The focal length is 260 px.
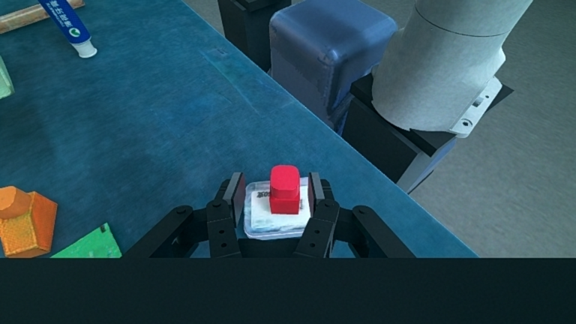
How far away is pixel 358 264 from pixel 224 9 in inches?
31.14

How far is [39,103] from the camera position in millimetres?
433

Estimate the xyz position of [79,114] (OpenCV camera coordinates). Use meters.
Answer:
(-0.336, -0.077, 0.420)

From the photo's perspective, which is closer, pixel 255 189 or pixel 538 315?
pixel 538 315

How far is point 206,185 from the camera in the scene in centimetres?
34.9

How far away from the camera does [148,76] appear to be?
1.548 ft

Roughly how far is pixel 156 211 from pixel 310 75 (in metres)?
0.377

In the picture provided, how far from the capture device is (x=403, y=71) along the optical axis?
1.138 ft

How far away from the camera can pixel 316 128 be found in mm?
404

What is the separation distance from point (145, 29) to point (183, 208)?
571 mm

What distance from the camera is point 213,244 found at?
113 mm

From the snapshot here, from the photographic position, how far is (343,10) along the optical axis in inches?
21.25

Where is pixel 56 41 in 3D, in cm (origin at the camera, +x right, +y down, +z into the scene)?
(-47.1, -24.5, 53.0)

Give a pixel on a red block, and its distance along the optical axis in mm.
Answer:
[286, 196], 260 mm

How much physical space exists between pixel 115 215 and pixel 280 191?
0.224 meters

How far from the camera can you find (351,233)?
144 millimetres

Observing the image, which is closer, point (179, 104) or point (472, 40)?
point (472, 40)

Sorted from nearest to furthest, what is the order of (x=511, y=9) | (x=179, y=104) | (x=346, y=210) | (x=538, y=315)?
(x=538, y=315) → (x=346, y=210) → (x=511, y=9) → (x=179, y=104)
